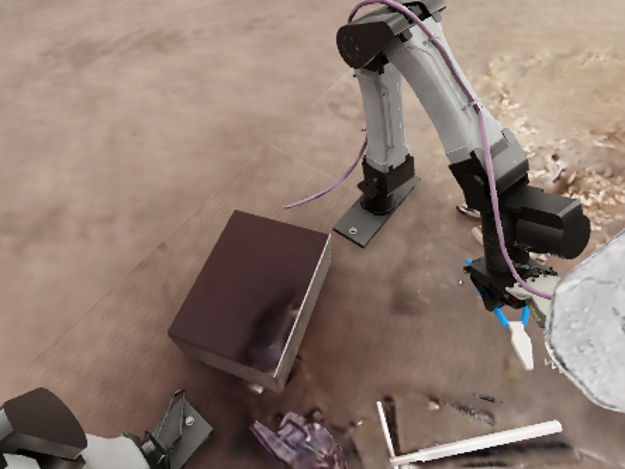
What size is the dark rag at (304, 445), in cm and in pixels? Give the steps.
True size ≈ 15.0 cm
Endpoints: (253, 422), (346, 465)
Size in pixels = sqrt((346 - 253)^2 + (465 - 422)^2) = 102 px
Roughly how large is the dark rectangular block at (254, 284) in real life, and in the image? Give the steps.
True size ≈ 27.0 cm
Endpoints: (221, 370), (280, 221)
Size in pixels = sqrt((280 - 221)^2 + (370 - 221)^2) = 160 px
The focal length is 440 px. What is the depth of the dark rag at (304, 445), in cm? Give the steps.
Depth = focal length * true size / size in pixels = 440 * 15.0 / 102 = 64.7 cm
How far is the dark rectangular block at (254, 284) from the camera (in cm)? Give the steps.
Depth = focal length * true size / size in pixels = 440 * 27.0 / 160 = 74.2 cm
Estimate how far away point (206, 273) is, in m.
0.749
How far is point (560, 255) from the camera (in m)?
0.523
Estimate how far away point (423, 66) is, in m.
0.547
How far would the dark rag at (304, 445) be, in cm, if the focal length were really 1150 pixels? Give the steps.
Depth = focal length * true size / size in pixels = 1150 * 15.0 / 102 = 169.1 cm
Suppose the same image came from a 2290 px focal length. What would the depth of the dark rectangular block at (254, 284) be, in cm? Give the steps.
Depth = focal length * true size / size in pixels = 2290 * 27.0 / 160 = 386.4 cm
